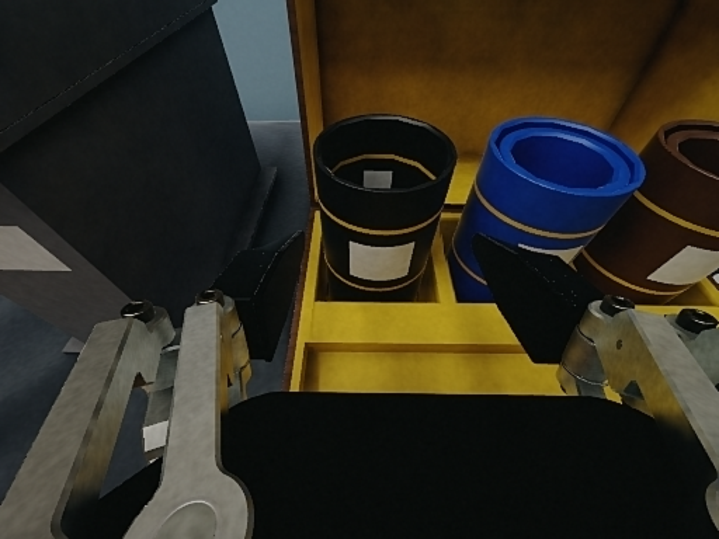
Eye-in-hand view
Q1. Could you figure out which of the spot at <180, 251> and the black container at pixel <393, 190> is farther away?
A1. That would be the spot at <180, 251>.

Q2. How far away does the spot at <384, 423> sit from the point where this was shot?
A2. Depth: 0.041m.

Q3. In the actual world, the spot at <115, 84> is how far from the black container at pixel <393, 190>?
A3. Roughly 0.135m in a straight line.

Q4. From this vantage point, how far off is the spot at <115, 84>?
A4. Somewhere near 0.135m.

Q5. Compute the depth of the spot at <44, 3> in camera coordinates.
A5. Maybe 0.101m.

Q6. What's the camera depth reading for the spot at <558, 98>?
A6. Its depth is about 0.241m.

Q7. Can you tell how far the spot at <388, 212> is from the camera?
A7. Roughly 0.122m.

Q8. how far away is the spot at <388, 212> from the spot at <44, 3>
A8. About 0.137m, straight-line.

